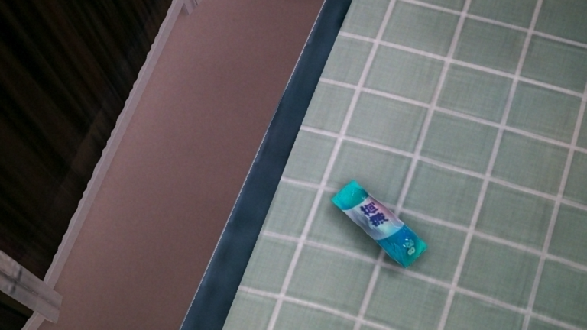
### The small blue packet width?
About 2.0 cm

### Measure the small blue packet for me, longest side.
About 6.4 cm

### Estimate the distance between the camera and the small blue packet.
About 49.8 cm

